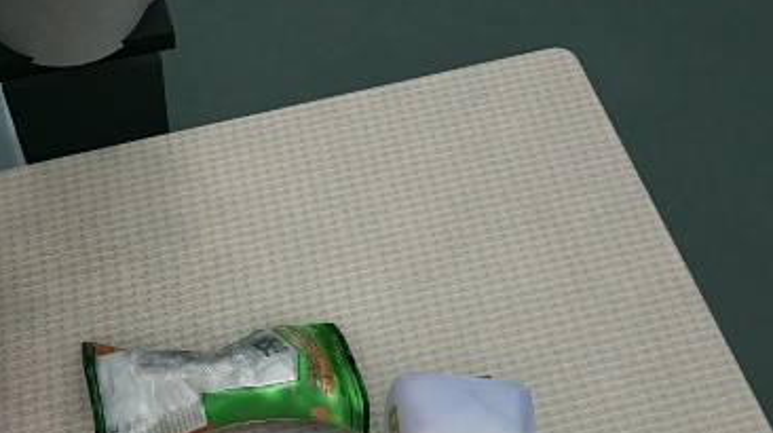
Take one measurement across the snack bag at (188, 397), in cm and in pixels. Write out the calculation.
Real size ≈ 19.6 cm
Opposite edges: (93, 411), (359, 373)
Apparent size = sqrt((359 - 93)^2 + (411 - 373)^2) = 269 px
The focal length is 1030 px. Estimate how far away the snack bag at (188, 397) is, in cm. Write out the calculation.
Distance from the camera = focal length * real size / apparent size = 1030 * 19.6 / 269 = 75.0 cm
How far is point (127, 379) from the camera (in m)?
0.733
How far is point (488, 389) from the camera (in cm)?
67.2
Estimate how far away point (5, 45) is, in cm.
87.8
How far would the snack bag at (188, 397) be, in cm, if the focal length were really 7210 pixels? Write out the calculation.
Distance from the camera = focal length * real size / apparent size = 7210 * 19.6 / 269 = 525.3 cm
